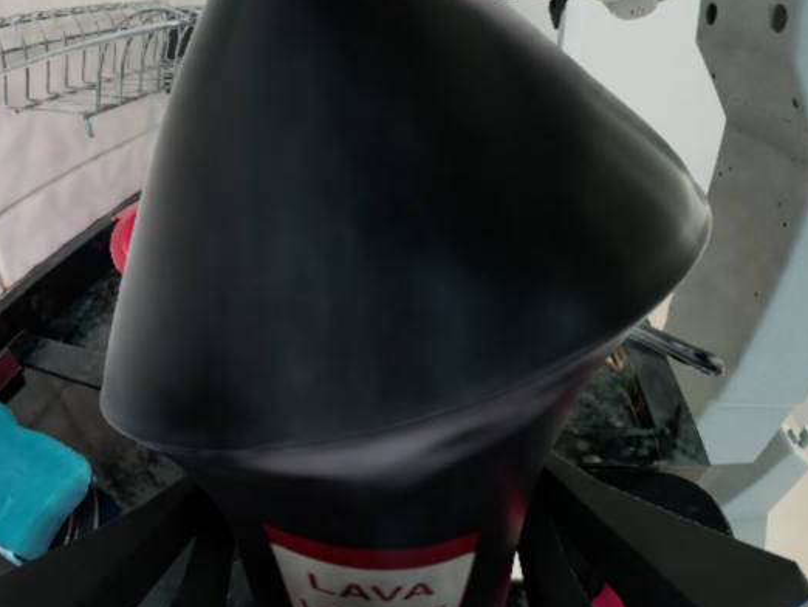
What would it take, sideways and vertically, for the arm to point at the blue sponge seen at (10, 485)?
About 0.211 meters left and 0.094 meters down.
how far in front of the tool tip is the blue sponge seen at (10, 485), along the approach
Estimated 0.049 meters.
